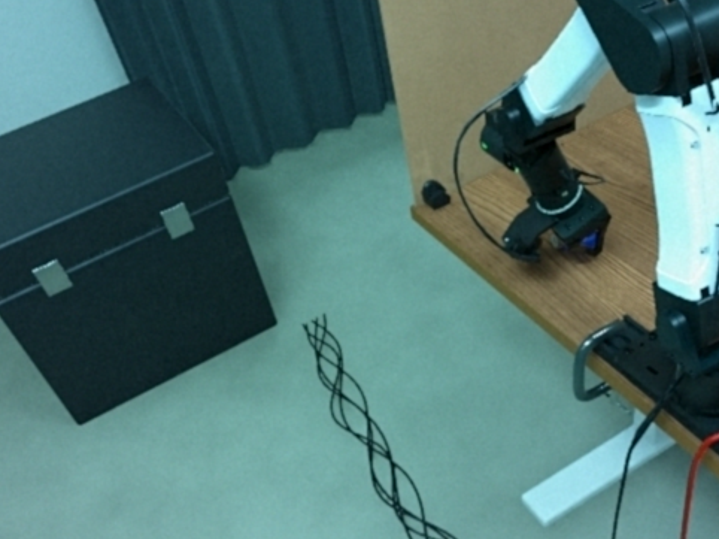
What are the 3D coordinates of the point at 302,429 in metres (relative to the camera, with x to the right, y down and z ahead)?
(-0.145, 0.402, 1.822)

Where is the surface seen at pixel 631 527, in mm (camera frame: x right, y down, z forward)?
(553, 525, 1472)

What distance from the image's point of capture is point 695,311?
0.69m

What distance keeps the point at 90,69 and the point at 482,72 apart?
1.75m

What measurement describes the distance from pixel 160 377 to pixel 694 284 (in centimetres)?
161.2

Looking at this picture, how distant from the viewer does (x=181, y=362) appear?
202.1 cm

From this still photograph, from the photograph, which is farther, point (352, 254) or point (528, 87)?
point (352, 254)

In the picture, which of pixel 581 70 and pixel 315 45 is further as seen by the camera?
pixel 315 45

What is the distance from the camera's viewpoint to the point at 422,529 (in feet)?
5.09

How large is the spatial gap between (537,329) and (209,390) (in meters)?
0.90

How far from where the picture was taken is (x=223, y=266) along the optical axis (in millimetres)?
1930

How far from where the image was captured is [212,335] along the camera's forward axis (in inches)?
79.81

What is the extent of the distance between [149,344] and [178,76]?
3.396ft

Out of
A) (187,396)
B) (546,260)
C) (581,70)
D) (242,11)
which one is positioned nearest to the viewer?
(581,70)

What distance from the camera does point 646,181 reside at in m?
1.13

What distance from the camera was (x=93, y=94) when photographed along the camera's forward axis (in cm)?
248.8

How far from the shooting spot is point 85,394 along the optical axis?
192.0cm
